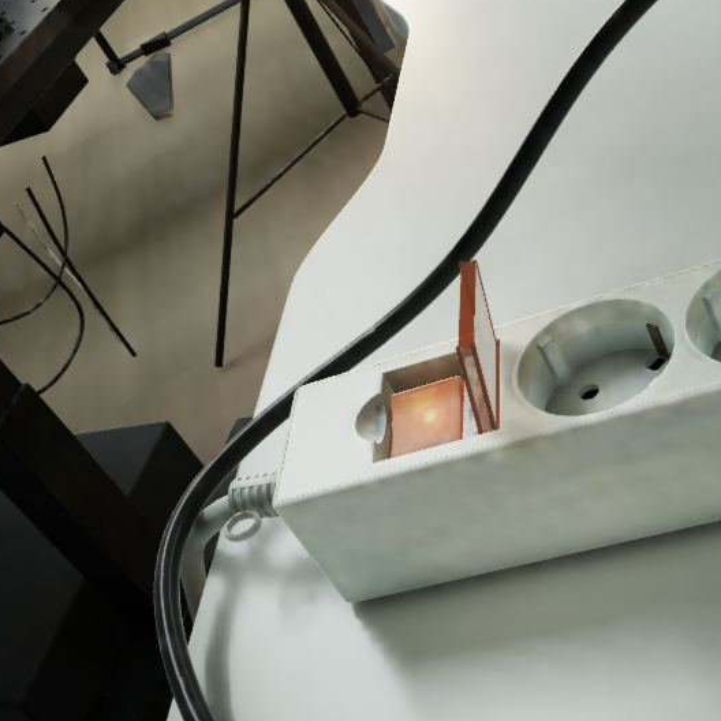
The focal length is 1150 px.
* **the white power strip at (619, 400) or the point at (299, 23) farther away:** The point at (299, 23).
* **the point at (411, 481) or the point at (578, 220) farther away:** The point at (578, 220).
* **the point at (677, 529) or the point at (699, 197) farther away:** The point at (699, 197).
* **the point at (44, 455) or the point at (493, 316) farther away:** The point at (44, 455).
